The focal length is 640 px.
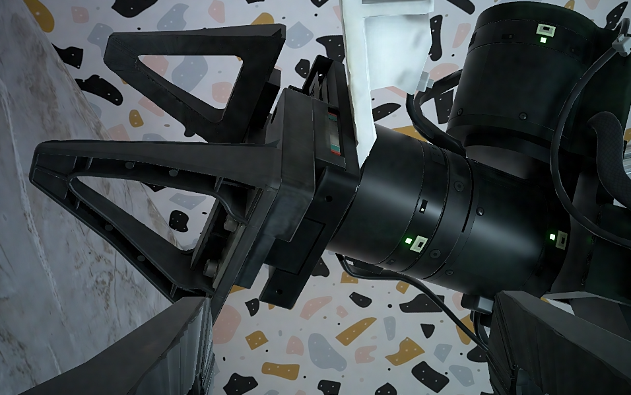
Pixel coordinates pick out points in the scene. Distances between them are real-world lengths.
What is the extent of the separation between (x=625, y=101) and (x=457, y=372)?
59.1 cm

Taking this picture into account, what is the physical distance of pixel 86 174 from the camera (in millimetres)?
202

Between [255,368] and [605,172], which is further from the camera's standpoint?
[255,368]

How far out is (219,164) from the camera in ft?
0.637

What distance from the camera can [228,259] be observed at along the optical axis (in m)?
0.204

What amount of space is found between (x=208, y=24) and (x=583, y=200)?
47.9cm

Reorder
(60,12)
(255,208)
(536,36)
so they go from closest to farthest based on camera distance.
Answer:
(255,208) < (536,36) < (60,12)

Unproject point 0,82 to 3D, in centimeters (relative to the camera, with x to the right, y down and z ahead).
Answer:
(-24.4, -8.9, 49.6)

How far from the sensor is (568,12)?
273 mm

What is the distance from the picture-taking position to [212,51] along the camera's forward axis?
0.285 meters

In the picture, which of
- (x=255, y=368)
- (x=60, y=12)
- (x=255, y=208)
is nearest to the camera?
(x=255, y=208)

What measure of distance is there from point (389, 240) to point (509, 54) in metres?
0.097

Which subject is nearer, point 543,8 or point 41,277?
point 543,8

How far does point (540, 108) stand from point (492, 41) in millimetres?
38

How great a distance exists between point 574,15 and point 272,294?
0.173 metres

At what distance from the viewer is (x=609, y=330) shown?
267 mm

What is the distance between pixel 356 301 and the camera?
87.8cm

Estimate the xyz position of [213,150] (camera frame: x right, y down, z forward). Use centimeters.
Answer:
(-3.2, -1.5, 20.1)

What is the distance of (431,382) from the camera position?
800 millimetres

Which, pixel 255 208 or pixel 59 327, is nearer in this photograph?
pixel 255 208

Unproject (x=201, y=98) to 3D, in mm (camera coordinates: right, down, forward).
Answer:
(-131, -114, 734)

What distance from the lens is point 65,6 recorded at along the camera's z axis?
623 mm

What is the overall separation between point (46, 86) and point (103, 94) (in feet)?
0.458
